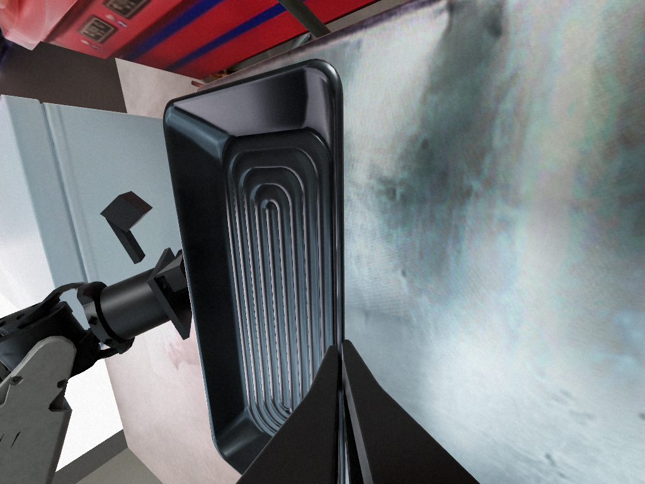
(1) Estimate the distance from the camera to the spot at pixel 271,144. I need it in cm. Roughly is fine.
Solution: about 12 cm
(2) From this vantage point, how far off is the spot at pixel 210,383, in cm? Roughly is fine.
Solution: about 17 cm
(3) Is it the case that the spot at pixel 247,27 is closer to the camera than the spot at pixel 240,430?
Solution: nope
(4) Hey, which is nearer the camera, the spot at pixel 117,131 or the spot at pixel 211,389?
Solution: the spot at pixel 211,389
